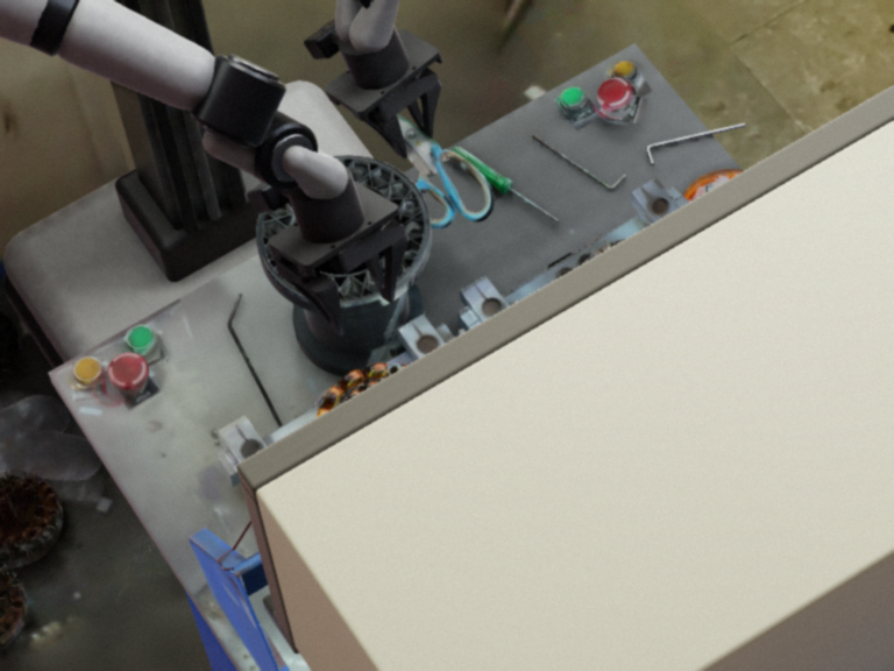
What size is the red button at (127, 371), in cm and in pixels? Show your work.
Actual size: about 4.0 cm
Endpoints: (107, 371), (148, 371)
Size in pixels = 148 - 107 = 41 px
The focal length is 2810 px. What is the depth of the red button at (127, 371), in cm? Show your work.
Depth = focal length * actual size / size in pixels = 2810 * 4.0 / 41 = 274.1 cm
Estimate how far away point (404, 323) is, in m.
2.71
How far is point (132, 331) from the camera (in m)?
2.75
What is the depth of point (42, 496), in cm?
354.2
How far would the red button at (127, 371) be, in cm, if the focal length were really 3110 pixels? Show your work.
Depth = focal length * actual size / size in pixels = 3110 * 4.0 / 41 = 303.4 cm
